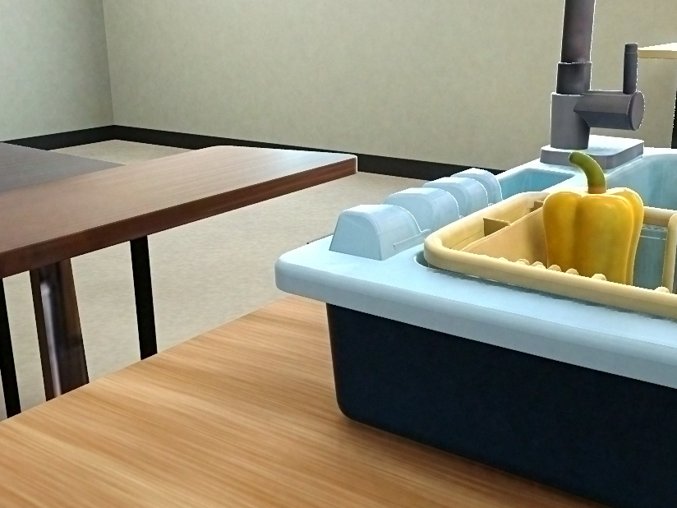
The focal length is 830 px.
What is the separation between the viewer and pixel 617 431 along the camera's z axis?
30.7cm

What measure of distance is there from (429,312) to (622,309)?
0.233ft

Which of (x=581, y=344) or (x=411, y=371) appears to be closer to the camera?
(x=581, y=344)

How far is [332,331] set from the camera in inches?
15.08

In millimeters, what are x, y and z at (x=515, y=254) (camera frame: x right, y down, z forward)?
(83, 0, 382)

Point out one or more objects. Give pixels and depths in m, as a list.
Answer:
- yellow dish rack (511, 229): 0.383 m
- gray faucet handle (632, 54): 0.521 m

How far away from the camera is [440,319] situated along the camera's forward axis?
0.31m

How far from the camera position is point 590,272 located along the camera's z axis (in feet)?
1.23

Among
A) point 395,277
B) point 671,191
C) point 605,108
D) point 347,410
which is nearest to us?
point 395,277

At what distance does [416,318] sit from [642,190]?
1.066ft

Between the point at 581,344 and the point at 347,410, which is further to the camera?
the point at 347,410

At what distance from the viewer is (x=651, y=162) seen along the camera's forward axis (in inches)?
23.09

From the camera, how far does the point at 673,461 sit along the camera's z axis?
0.970 ft

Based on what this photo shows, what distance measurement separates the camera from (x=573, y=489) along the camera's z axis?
0.33 metres

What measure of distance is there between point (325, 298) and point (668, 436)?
143mm

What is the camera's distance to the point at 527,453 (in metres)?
0.34

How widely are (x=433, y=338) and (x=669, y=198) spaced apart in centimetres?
33.0

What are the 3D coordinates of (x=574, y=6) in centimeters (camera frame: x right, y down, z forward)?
(15.6, -16.3, 53.7)
